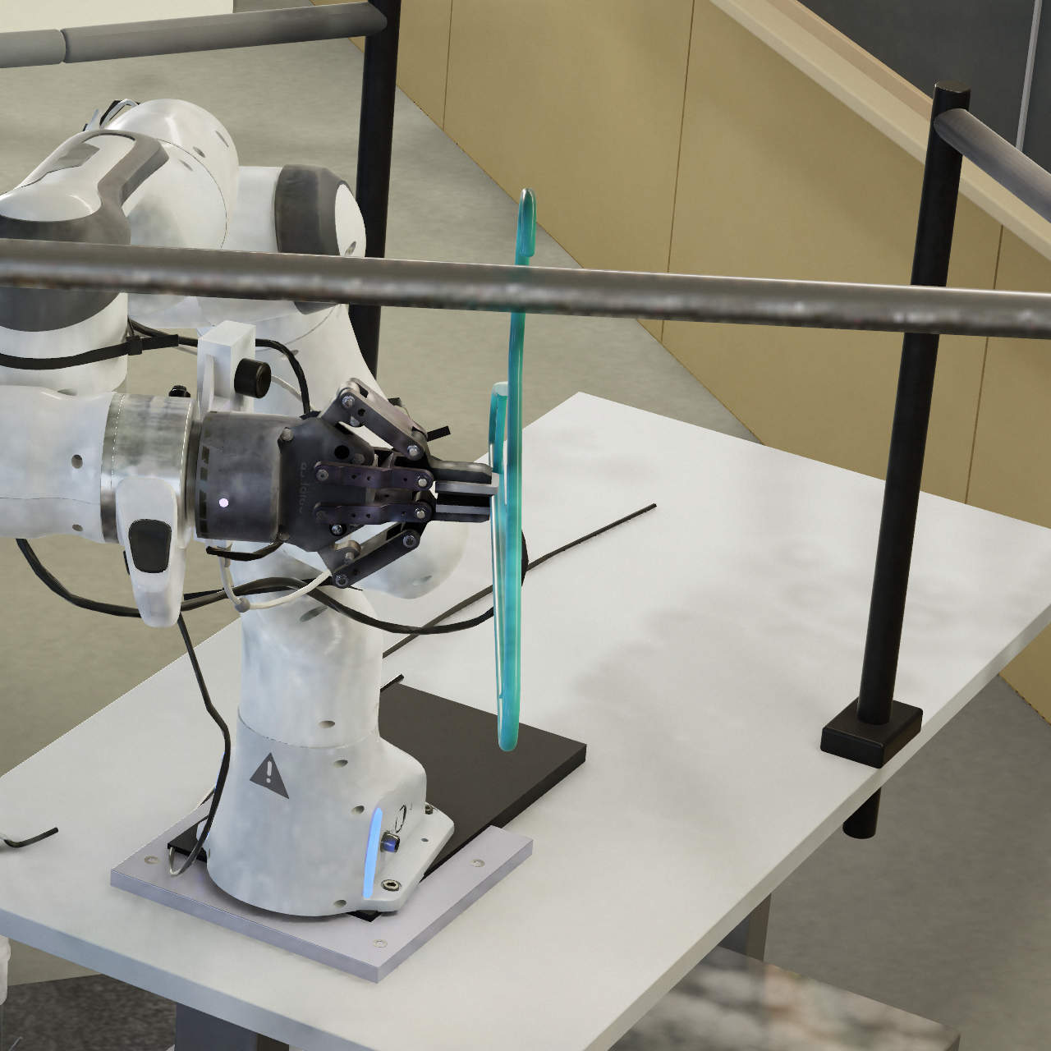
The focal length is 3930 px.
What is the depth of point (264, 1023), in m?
3.001
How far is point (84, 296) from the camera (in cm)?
228.1
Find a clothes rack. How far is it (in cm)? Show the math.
Position in the image: (430, 292)
Edges: (524, 312), (526, 265)
Span in pixels = √((526 − 524)² + (312 − 265)²) = 47 px
Real span ≈ 2.5 cm
Depth = focal length × real span ÷ span in pixels = 3930 × 2.5 ÷ 47 = 209.0 cm
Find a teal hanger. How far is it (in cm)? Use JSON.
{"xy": [511, 516], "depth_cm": 204.3}
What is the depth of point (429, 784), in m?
3.293
